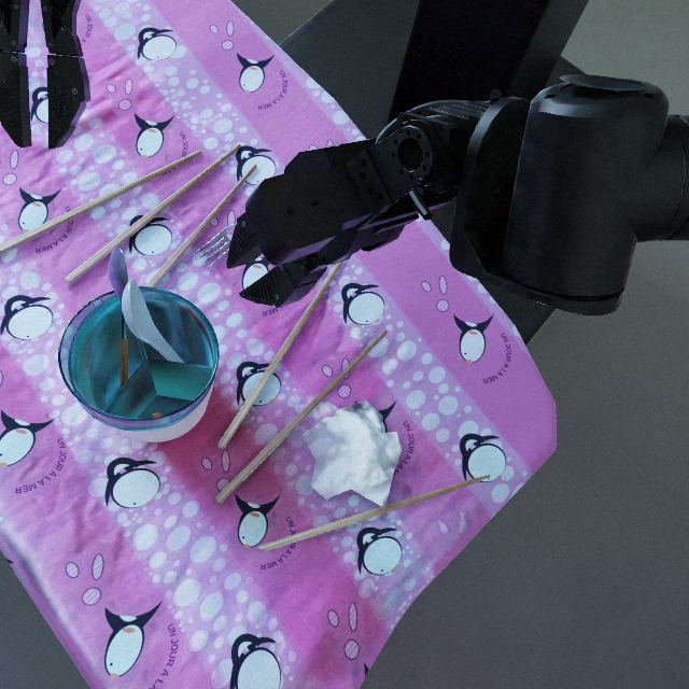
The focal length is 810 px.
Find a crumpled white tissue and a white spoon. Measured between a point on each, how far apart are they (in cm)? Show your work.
Crumpled white tissue: at (342, 440), depth ≈ 77.6 cm
White spoon: at (144, 326), depth ≈ 70.8 cm
Difference in the image plane ≈ 20.3 cm
Depth difference = 77.6 - 70.8 = 6.8 cm
Distance = √(difference in the image plane² + depth difference²) = √(20.3² + 6.8²) = 21.4 cm
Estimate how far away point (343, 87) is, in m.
1.22
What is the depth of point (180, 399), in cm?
78.1
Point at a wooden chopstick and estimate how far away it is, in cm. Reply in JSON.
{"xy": [16, 243], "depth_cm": 81.8}
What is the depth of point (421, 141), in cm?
48.9
